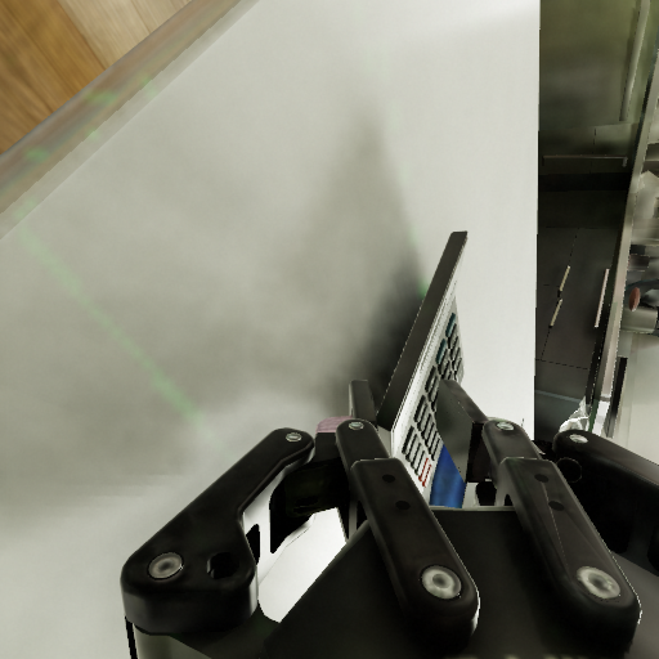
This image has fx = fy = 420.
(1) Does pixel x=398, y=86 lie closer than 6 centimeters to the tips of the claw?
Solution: no
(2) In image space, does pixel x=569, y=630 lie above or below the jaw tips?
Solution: below
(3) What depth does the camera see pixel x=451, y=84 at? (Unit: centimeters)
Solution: 22.1 centimeters
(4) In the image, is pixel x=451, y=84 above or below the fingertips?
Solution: above
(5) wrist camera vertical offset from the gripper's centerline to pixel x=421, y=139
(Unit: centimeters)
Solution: up: 10.7 centimeters
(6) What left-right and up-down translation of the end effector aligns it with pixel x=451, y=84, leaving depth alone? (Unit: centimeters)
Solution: right: 3.6 centimeters; up: 13.8 centimeters
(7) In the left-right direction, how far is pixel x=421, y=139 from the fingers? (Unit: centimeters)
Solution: right: 1.6 centimeters
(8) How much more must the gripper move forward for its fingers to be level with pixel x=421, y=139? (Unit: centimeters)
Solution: 6.5 centimeters
